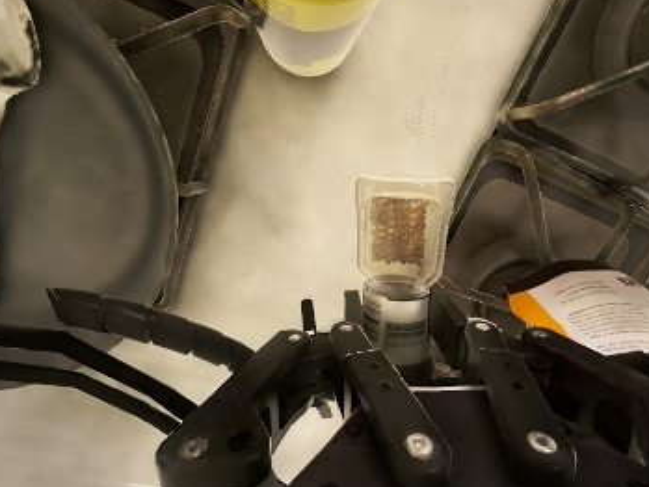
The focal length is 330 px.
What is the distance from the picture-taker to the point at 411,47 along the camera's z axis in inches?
8.22

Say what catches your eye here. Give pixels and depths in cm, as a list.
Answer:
- silver spoon [10, 64]: 16.5 cm
- grinder [400, 329]: 14.1 cm

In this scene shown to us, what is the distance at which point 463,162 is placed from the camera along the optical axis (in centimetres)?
23.5

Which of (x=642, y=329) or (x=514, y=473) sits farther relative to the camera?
(x=642, y=329)

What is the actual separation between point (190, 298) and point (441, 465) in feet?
0.761

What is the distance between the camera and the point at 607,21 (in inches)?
8.86

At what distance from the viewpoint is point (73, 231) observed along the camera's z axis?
0.634ft

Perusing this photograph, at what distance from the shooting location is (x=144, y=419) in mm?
108

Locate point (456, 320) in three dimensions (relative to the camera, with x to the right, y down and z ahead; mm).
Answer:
(54, 31, 129)

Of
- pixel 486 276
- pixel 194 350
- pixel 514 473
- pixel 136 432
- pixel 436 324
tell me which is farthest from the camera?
pixel 486 276

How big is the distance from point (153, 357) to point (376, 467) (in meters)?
0.250

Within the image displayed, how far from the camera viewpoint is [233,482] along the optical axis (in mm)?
69

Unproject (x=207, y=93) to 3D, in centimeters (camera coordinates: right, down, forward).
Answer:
(-7.5, -9.8, 22.2)

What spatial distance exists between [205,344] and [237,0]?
194 mm

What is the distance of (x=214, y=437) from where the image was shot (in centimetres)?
7.5

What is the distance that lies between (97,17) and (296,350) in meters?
0.236

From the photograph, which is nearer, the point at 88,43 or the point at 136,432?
the point at 88,43

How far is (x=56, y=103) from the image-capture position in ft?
0.563
